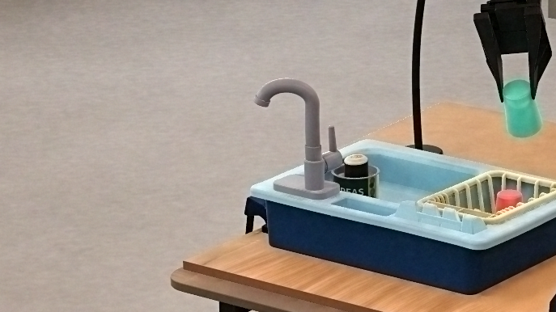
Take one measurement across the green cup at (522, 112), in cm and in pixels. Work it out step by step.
Physical size ≈ 7.9 cm
Endpoints: (518, 79), (525, 137)
Apparent size = √((525 - 518)² + (137 - 79)²) = 58 px
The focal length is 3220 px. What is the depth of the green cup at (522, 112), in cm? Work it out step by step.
Distance from the camera = focal length · physical size / apparent size = 3220 · 7.9 / 58 = 438.6 cm
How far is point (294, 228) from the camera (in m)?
4.356
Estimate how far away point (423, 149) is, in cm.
486.2
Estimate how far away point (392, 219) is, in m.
4.249
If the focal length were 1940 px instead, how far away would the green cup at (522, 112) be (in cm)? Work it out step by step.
Distance from the camera = focal length · physical size / apparent size = 1940 · 7.9 / 58 = 264.2 cm
